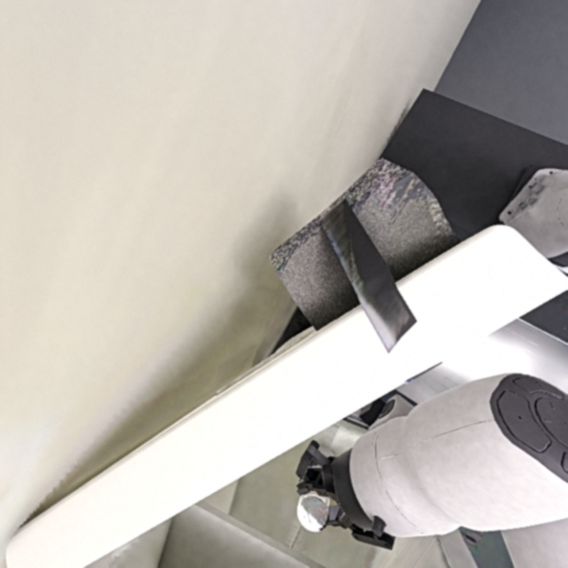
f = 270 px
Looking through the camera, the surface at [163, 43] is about 11.5 cm away.
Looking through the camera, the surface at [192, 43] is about 12.6 cm away.
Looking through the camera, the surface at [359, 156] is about 57.2 cm away.
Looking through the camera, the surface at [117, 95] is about 10.9 cm away.
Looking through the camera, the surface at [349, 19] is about 25.1 cm away.
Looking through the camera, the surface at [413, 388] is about 57.0 cm away.
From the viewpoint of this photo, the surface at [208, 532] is 25.8 cm away.
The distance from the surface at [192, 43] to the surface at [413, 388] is 63.8 cm.
